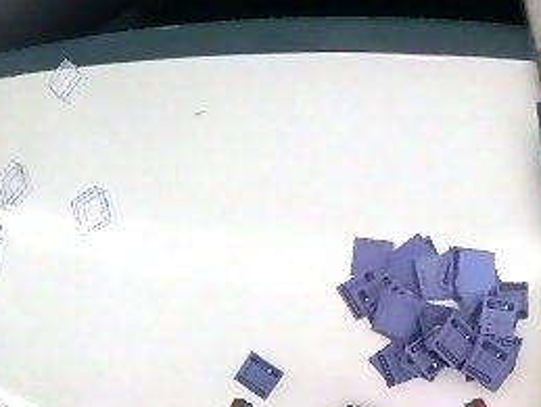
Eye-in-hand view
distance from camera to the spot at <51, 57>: 42.3cm
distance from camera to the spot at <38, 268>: 37.5cm
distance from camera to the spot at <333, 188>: 31.3cm
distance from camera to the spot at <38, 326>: 36.5cm
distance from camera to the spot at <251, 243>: 32.3cm
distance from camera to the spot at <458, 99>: 29.8cm
